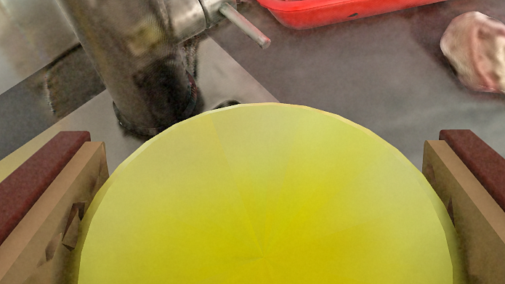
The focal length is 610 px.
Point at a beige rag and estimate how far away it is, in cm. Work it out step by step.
Position in the image: (482, 54)
Edges: (483, 91), (502, 23)
Span in pixels = √((502 − 483)² + (91 − 23)²) = 71 px
Real span ≈ 5.1 cm
Distance from the camera = focal length × real span / span in pixels = 610 × 5.1 / 71 = 43.8 cm
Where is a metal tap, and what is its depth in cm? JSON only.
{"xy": [131, 42], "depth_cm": 35.0}
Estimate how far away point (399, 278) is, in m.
0.051
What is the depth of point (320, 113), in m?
0.060
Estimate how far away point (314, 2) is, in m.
0.438
